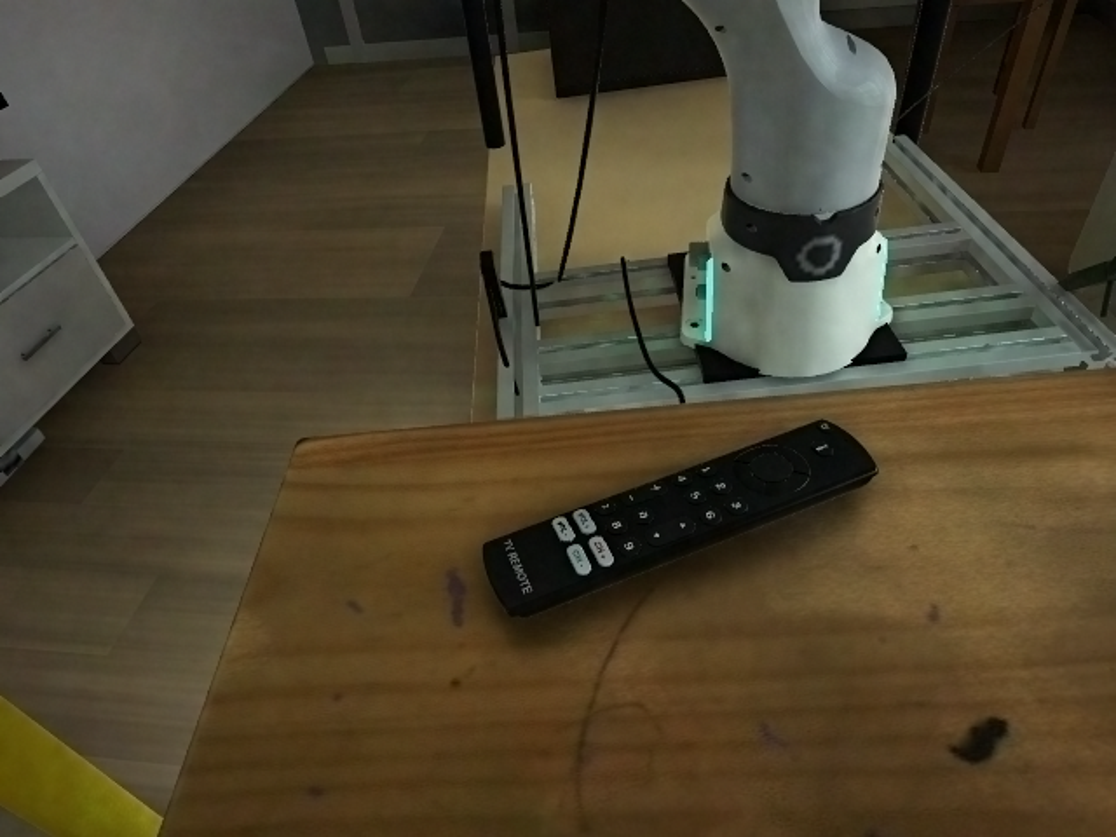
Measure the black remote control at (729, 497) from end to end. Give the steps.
Actual size ≈ 15.7 cm
Opposite edges: (490, 586), (864, 448)
Size in the image = √((864 - 490)² + (586 - 448)²) = 399 px
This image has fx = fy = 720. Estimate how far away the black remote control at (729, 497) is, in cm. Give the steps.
Depth = focal length × actual size / size in the image = 720 × 15.7 / 399 = 28.3 cm
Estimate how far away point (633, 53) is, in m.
1.218
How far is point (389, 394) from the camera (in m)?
1.884
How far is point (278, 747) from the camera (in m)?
0.241
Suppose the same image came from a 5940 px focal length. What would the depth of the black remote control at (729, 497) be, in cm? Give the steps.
Depth = focal length × actual size / size in the image = 5940 × 15.7 / 399 = 233.7 cm
